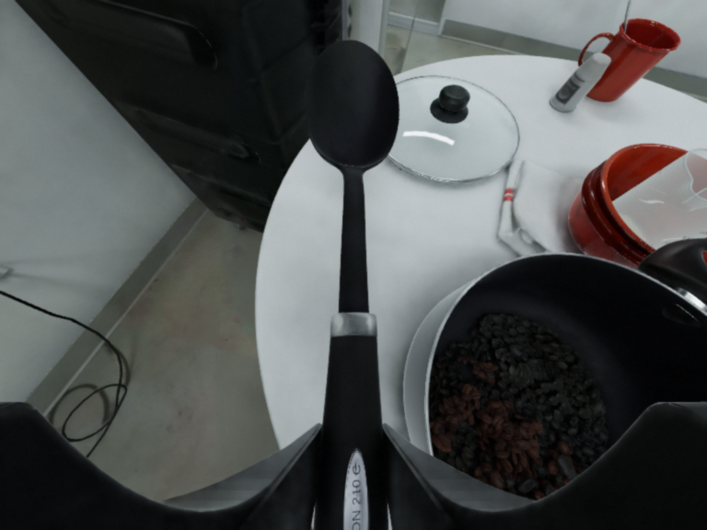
[INFO] the glass pot lid at (446,140) range from camera: 335 millimeters
[INFO] the black ladle at (363,103) observed depth: 185 millimeters
[INFO] viewer distance to the stacked red bowls at (596,209): 245 millimeters
[INFO] the spot at pixel (268,23) z-depth: 344 millimeters
[INFO] farther one between the grey shaker at (572,88) and the spot at pixel (477,209): the grey shaker at (572,88)
[INFO] the spot at pixel (37,196) depth value: 632 millimeters
